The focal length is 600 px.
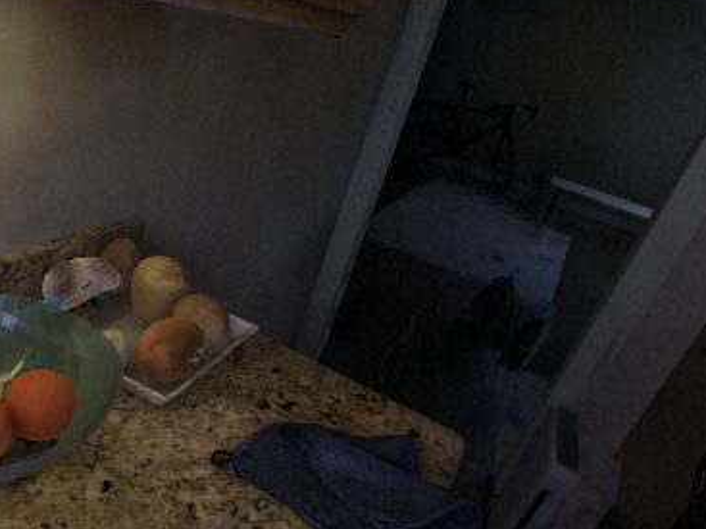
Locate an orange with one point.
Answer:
(35, 395)

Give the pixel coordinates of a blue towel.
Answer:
(426, 510)

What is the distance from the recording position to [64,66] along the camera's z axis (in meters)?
0.762

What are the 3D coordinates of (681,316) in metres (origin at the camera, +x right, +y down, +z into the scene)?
(0.987, 0.171, 2.028)

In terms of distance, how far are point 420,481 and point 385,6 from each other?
1.487 meters

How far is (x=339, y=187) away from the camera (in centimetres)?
215.4

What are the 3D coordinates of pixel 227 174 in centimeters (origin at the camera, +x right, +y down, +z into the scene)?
(-27.7, -19.5, 131.6)

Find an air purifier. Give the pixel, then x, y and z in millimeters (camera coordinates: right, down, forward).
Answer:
(537, 493), at (529, 676, 1824)

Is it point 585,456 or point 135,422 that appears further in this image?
point 585,456

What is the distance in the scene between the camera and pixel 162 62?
3.134ft

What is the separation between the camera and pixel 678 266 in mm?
1999

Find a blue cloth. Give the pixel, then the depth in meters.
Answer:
(283, 470), 0.711 meters

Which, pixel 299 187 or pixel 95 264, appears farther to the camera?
pixel 299 187

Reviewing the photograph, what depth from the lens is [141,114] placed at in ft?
3.122

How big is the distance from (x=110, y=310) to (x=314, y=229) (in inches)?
47.60

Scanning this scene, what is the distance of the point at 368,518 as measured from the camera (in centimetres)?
66.5

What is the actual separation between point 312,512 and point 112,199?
1.970ft

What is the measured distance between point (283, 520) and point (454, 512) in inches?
8.96

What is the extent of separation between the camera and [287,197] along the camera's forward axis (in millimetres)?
1716

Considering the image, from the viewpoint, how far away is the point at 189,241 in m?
1.267

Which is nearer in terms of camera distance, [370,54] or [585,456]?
[370,54]
